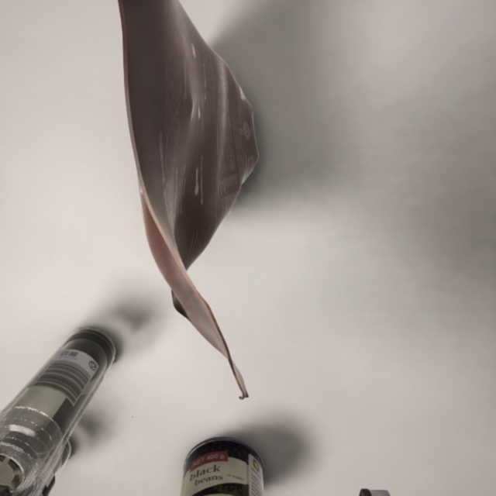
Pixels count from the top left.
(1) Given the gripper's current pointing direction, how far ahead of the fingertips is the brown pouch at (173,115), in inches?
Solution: The brown pouch at (173,115): 2.6 in.
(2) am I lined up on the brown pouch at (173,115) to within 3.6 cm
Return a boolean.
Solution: False
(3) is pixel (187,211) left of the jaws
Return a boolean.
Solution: True
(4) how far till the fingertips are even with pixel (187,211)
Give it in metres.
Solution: 0.101 m.
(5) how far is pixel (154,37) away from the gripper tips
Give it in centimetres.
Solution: That's about 11.4 cm.
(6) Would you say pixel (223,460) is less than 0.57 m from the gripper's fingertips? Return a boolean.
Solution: True
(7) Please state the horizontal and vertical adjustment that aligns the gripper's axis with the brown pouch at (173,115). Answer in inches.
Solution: The gripper should go 0.3 in to the left and 3.1 in up.
